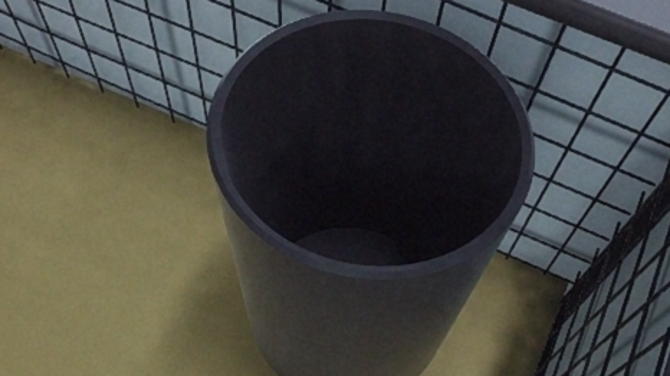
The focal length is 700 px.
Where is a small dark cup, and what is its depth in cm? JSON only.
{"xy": [324, 180], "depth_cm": 18.9}
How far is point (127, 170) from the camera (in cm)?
21.8
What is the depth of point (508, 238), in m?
0.214
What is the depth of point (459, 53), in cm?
14.3
